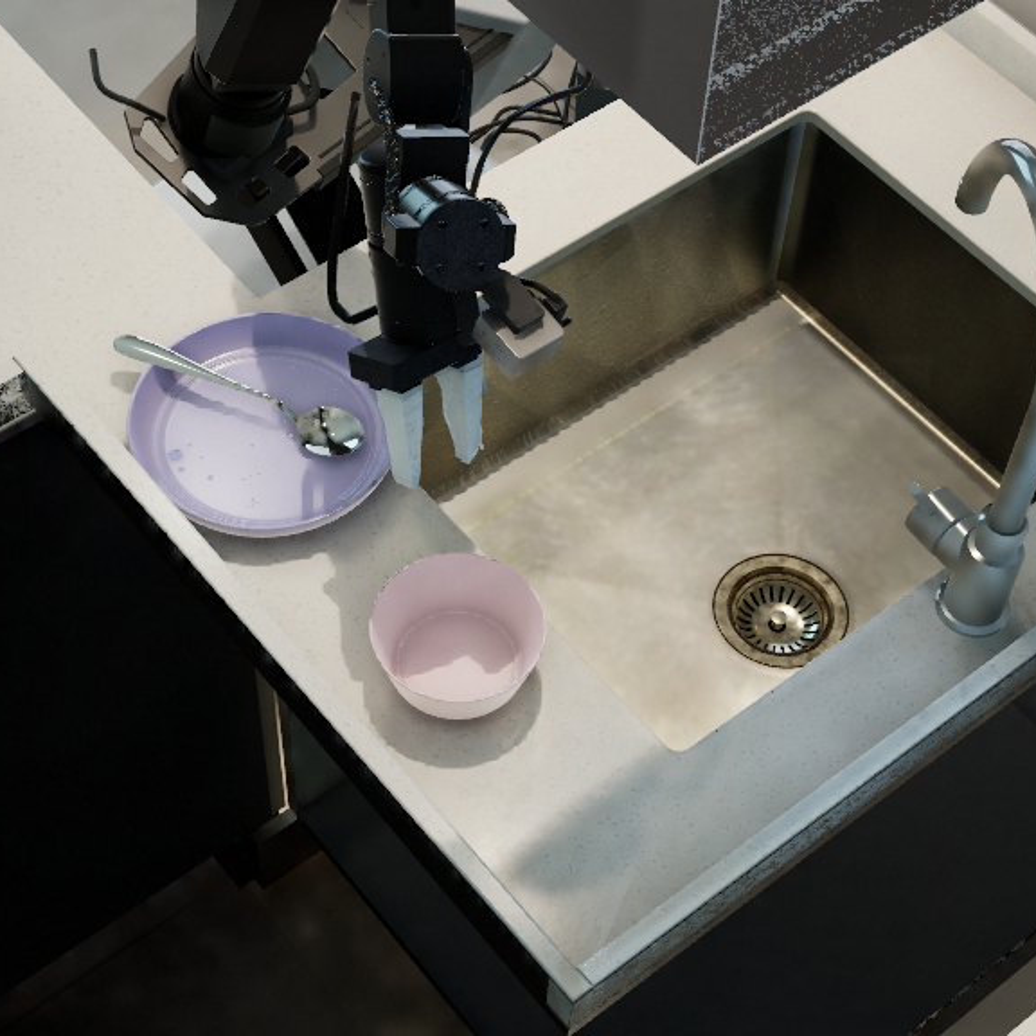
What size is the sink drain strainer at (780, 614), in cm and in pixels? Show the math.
Real size ≈ 7.7 cm
Edge pixels: (732, 614), (826, 614)
Size in pixels = 826 − 732 = 94 px
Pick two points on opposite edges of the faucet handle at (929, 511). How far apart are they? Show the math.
Real size ≈ 4.0 cm
Edge pixels: (910, 530), (952, 491)
Size in pixels = √((952 − 910)² + (530 − 491)²) = 57 px
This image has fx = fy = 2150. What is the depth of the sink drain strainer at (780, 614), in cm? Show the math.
Distance from the camera = focal length × real size / size in pixels = 2150 × 7.7 / 94 = 176.1 cm
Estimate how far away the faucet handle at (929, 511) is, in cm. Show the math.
Distance from the camera = focal length × real size / size in pixels = 2150 × 4.0 / 57 = 150.9 cm
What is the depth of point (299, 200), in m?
2.37
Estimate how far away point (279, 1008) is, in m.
2.23
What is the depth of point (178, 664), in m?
1.91
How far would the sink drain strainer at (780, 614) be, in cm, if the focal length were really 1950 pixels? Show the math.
Distance from the camera = focal length × real size / size in pixels = 1950 × 7.7 / 94 = 159.7 cm
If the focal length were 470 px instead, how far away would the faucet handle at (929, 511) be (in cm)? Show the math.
Distance from the camera = focal length × real size / size in pixels = 470 × 4.0 / 57 = 33.0 cm
